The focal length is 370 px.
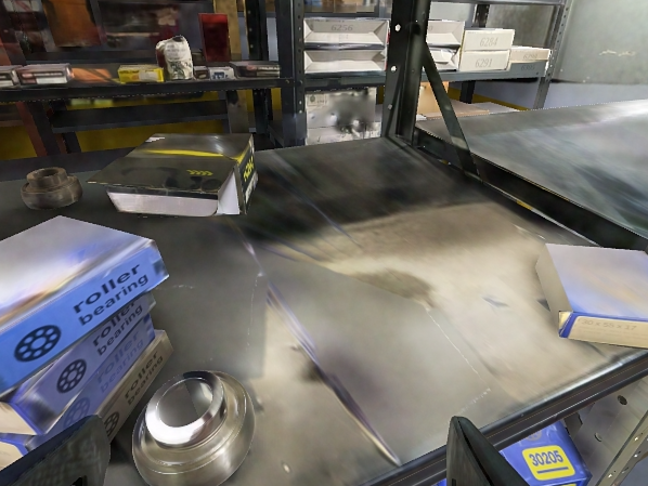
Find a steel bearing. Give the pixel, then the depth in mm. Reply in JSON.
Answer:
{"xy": [179, 433], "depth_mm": 148}

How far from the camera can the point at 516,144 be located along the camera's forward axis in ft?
1.531

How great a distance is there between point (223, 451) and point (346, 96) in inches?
41.01

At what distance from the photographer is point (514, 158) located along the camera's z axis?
0.422 m

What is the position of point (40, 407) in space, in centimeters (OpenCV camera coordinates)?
(-9.3, 5.3, 13.3)

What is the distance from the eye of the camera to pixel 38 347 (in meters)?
0.129

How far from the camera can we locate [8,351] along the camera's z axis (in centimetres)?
12.2

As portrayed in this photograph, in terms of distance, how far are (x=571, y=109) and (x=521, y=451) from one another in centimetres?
58.3

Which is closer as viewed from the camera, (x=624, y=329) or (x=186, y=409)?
(x=186, y=409)

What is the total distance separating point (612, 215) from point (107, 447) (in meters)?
0.376

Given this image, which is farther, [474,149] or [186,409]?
[474,149]

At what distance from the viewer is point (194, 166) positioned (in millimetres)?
305

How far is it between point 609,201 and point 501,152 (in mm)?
139

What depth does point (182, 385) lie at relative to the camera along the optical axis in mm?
167

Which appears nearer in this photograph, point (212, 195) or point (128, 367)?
point (128, 367)

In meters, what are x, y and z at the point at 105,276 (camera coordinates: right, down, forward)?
(-0.082, 0.011, 0.146)

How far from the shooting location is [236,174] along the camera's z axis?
39.6 centimetres

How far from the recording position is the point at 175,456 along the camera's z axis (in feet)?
0.497
